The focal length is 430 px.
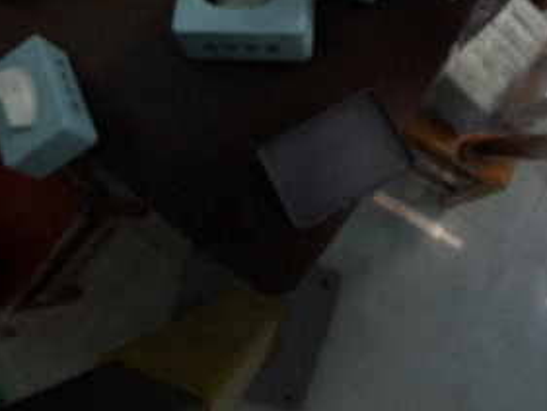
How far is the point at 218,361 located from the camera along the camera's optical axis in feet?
2.058

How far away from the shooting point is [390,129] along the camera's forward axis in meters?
0.481

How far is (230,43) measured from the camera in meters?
0.463

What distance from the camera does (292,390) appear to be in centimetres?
118.6

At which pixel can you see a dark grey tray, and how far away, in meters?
(310, 184), 0.489 meters

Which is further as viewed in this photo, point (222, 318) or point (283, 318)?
point (283, 318)

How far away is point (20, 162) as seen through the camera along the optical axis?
0.465 meters

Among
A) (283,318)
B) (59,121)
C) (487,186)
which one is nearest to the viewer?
(59,121)

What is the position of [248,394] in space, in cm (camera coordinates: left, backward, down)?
(6.7, -120.1, 56.0)

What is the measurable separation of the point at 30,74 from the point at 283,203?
0.354 m

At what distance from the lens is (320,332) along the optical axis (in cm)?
119.0

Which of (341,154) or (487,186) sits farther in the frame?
(487,186)

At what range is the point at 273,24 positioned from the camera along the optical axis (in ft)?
1.411

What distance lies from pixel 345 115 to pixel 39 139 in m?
0.363

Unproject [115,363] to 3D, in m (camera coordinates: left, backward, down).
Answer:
(0.196, -0.512, 0.210)

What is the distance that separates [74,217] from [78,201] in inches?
1.50

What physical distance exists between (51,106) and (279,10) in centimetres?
29.0

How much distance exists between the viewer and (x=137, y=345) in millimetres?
580
